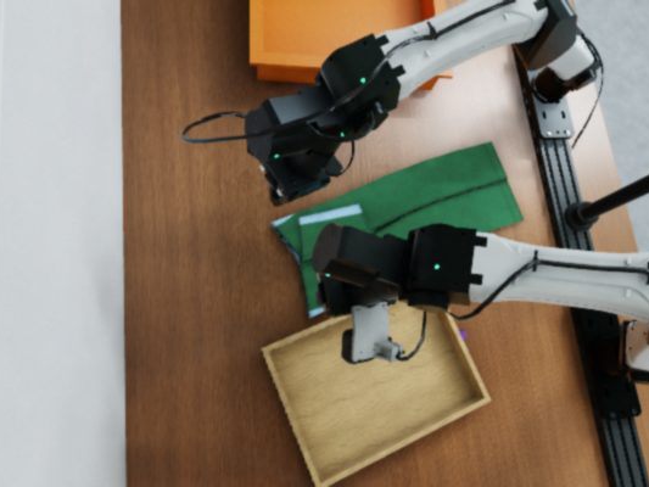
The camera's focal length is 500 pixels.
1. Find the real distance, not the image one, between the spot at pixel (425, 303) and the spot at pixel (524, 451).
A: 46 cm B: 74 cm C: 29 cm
A
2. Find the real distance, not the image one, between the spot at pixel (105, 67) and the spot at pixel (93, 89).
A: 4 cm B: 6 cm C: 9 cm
C
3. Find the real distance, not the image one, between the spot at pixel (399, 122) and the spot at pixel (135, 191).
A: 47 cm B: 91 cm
A
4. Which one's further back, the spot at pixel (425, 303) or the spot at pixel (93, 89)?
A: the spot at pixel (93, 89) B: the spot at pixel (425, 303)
A
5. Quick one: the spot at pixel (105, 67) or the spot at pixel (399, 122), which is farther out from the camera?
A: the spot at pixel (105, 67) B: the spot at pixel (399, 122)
B
